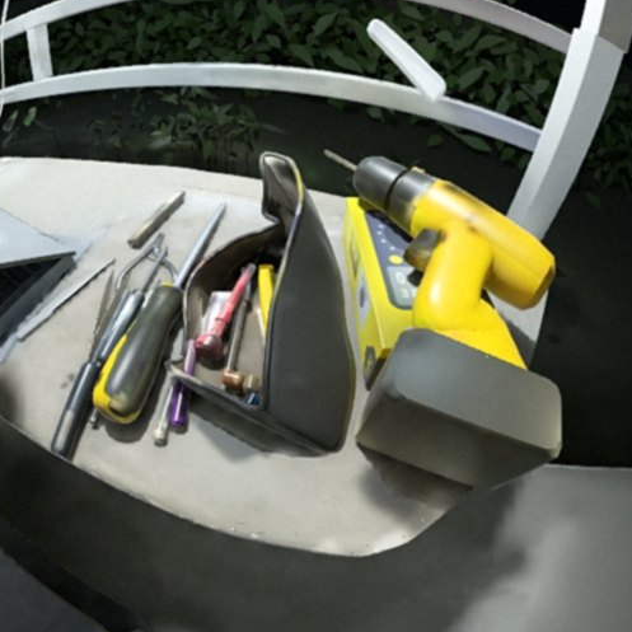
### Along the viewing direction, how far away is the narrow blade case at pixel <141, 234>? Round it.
30 cm

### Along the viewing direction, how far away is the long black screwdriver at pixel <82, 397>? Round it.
19 cm

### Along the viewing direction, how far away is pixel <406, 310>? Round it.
22 cm

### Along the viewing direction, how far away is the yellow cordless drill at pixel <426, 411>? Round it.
15 cm

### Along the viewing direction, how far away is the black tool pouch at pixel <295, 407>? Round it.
19 cm

